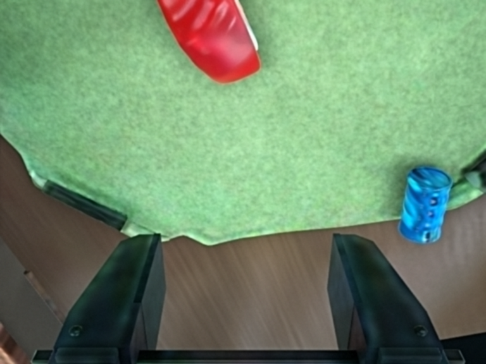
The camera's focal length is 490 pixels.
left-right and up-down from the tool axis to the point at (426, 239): right 0.097 metres, then down 0.060 metres
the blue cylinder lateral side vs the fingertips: right
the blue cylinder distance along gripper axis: 0.094 metres
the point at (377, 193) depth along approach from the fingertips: 0.119 metres
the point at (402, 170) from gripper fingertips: 0.148 metres
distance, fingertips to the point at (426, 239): 0.148 metres
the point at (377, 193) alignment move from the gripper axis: right 0.075 metres, then down 0.047 metres
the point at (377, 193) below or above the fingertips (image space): above
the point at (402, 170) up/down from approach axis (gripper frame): down 0.031 metres
